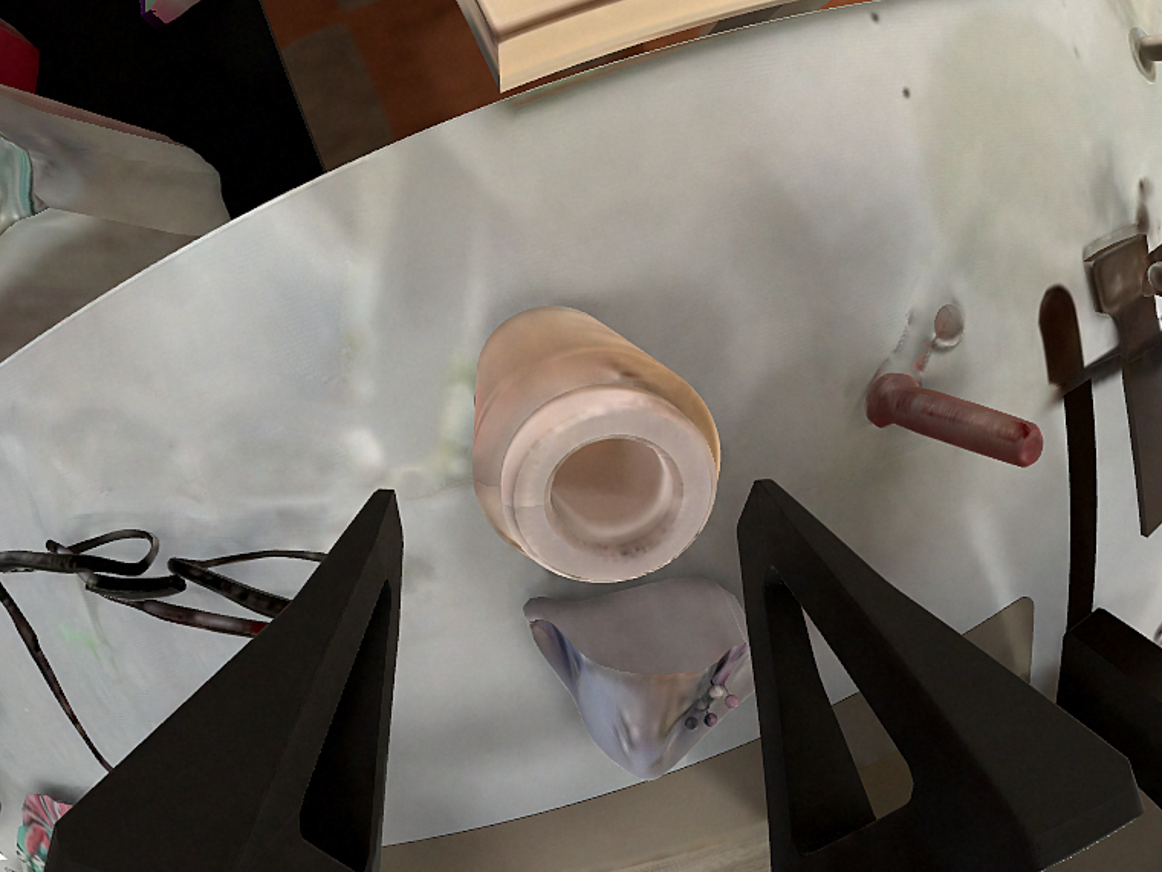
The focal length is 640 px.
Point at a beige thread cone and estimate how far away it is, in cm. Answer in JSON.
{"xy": [610, 476], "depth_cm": 11.2}
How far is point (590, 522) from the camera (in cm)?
9.4
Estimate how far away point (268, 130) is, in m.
0.467
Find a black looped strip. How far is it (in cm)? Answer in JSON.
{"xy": [262, 605], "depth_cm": 15.8}
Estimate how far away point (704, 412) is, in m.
0.092
